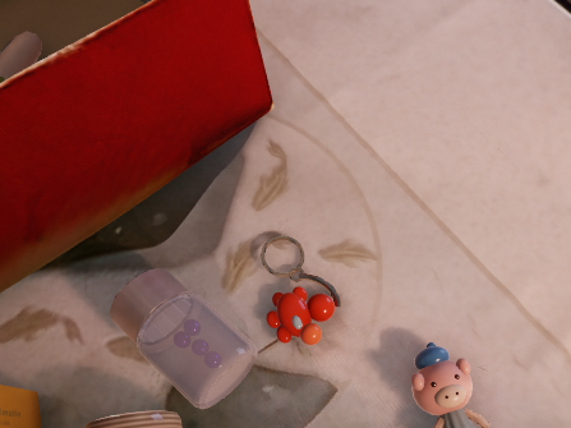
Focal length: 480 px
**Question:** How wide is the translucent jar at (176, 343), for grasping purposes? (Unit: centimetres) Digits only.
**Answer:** 4.0

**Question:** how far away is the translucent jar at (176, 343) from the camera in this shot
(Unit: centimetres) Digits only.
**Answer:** 22.6

